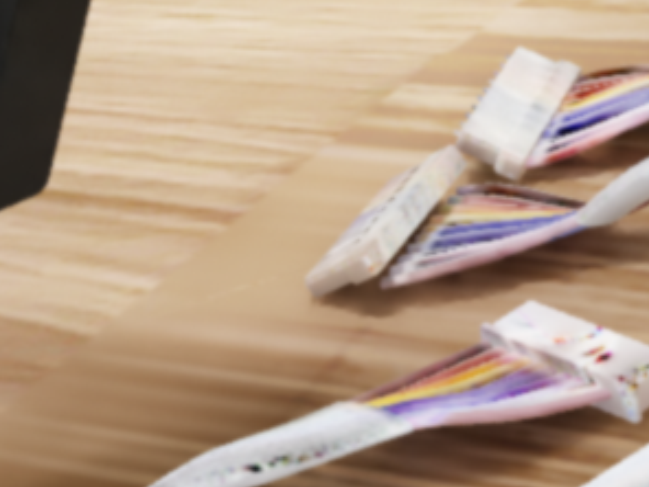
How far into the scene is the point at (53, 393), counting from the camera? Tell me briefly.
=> Looks like 33.2 centimeters.
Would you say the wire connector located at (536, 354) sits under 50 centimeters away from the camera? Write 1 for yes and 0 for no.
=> 1
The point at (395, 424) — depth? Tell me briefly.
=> It's roughly 29.7 centimeters from the lens.
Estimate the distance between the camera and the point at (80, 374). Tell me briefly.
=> Estimated at 33.5 centimeters.
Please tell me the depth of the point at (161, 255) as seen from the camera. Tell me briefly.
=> I'd estimate 35.9 centimeters.
